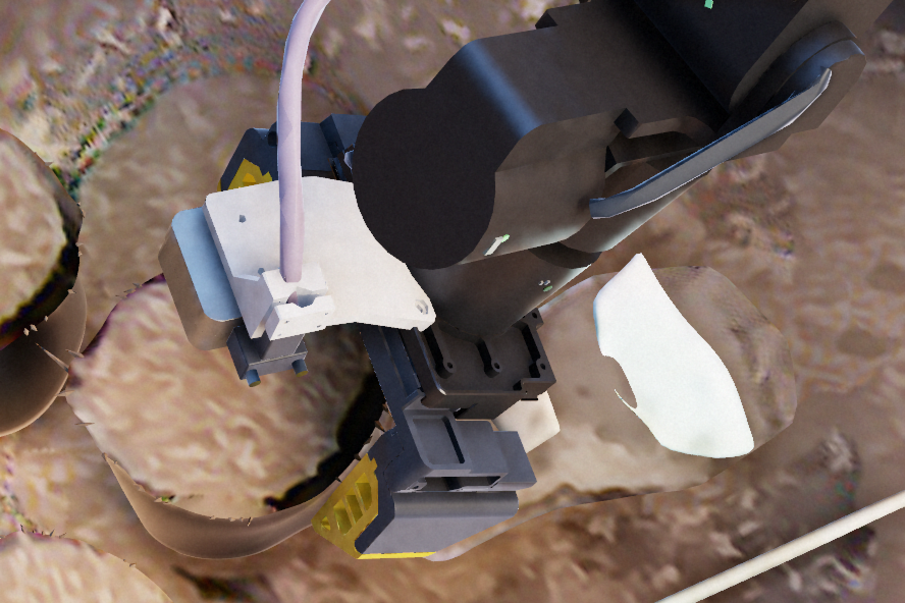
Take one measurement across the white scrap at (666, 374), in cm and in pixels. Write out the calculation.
Real size ≈ 8.0 cm
Opposite edges: (602, 288), (728, 457)
Apparent size = √((728 − 602)² + (457 − 288)²) = 211 px
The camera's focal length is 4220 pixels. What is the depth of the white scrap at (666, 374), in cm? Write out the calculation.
Distance = focal length × real size / apparent size = 4220 × 8.0 / 211 = 160.0 cm
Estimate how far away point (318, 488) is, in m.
1.445
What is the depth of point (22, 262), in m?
1.470
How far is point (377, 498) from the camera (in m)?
1.412
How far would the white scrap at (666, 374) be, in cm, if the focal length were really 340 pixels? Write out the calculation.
Distance = focal length × real size / apparent size = 340 × 8.0 / 211 = 12.9 cm
